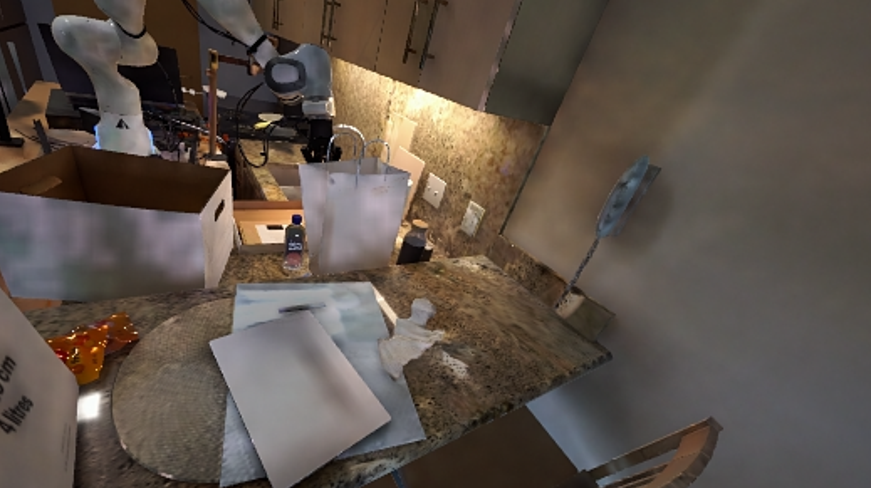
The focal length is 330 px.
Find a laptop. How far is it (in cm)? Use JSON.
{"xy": [286, 373], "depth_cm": 58.2}
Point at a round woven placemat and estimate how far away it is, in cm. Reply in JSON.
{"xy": [177, 381], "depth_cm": 53.7}
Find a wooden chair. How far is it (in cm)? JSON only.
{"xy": [507, 458], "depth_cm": 85.5}
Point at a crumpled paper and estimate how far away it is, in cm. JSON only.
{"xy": [391, 356], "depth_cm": 64.8}
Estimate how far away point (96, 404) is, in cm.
48.5
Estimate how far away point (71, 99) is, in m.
1.273
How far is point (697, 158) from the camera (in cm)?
70.4
